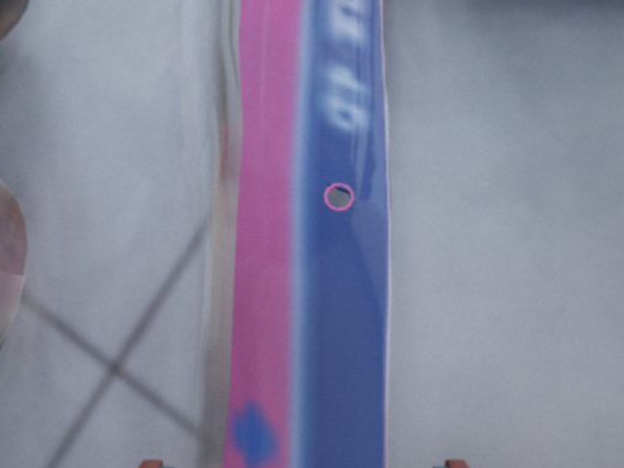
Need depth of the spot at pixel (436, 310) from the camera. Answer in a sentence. The range from the camera to the spot at pixel (436, 310) is 17 cm.
